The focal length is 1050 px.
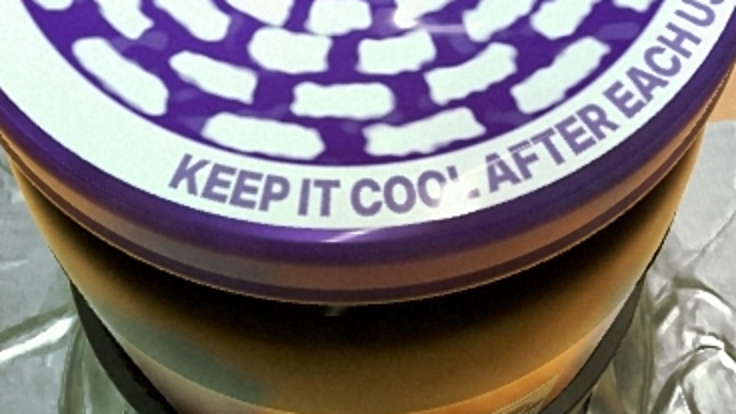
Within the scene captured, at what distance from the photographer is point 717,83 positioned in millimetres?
72

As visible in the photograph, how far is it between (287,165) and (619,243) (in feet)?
0.105

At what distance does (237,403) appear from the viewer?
0.101 m

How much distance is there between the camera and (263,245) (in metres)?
0.067

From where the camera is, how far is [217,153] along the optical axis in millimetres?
69

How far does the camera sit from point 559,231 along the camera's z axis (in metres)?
0.072

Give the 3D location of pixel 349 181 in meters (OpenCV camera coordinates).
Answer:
(-0.001, -0.002, 0.068)

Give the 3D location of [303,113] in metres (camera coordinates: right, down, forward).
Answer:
(-0.004, -0.006, 0.072)

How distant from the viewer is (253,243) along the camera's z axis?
6.7 centimetres

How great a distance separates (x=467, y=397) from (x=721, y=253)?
0.422ft

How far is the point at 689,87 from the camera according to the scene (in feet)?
0.232

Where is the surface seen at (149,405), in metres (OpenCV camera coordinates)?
(-0.027, 0.025, 0.132)

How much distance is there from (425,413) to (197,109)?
42mm

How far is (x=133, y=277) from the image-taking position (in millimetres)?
85

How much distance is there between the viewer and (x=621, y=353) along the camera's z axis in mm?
196
